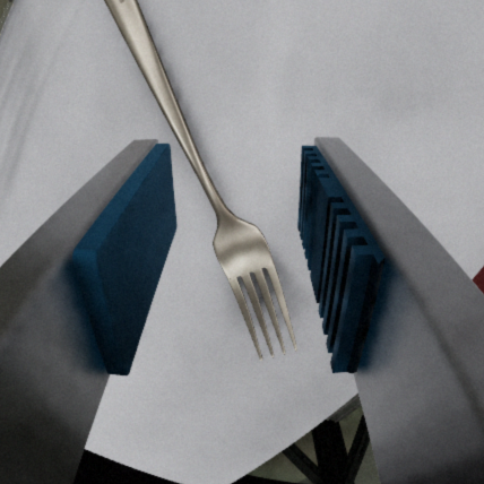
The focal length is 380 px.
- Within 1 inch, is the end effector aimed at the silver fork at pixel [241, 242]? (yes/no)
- no
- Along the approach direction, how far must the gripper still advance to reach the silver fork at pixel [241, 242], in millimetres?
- 65 millimetres more.
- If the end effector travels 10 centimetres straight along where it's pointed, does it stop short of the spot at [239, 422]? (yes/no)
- no
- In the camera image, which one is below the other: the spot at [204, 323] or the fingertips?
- The spot at [204, 323] appears below the fingertips in the camera image.
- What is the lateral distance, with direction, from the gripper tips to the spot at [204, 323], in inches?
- That's 0.7 inches left.
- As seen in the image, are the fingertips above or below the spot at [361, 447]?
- The fingertips appear above the spot at [361, 447] in the image.
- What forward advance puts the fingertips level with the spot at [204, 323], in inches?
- It's 2.5 inches.
